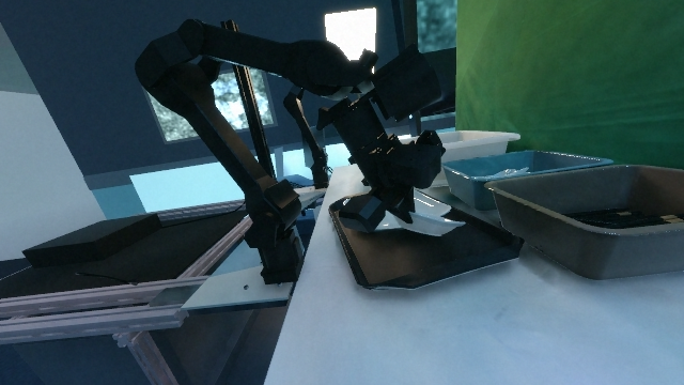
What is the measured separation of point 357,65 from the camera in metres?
0.221

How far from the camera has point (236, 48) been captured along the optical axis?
10.37 inches

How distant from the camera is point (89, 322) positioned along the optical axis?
37.3 cm

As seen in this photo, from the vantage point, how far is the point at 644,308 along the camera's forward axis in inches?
9.24

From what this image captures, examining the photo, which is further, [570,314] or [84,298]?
[84,298]

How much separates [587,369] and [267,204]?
0.392m

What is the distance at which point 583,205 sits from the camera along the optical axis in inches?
16.65

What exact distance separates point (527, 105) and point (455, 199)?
0.401 metres

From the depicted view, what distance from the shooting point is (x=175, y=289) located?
41.3 cm

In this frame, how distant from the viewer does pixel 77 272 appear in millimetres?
616

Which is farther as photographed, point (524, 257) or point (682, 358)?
point (524, 257)

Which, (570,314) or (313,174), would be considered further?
(313,174)

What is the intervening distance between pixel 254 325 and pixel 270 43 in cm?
111.6

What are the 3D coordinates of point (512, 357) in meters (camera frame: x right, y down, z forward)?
(0.174, 0.169, 0.209)

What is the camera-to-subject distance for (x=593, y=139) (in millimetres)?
493

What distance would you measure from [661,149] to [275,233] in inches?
28.63

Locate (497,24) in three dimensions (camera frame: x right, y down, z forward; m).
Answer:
(0.556, -0.602, 0.733)
